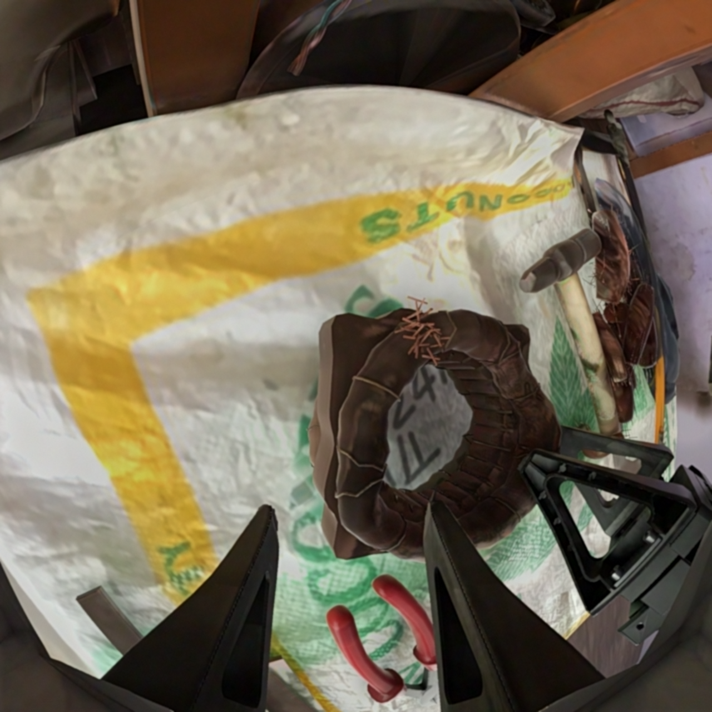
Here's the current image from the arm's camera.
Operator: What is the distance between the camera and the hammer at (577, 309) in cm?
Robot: 24.1
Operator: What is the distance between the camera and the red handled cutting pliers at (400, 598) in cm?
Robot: 16.8
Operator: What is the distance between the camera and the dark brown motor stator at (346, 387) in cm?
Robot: 14.5
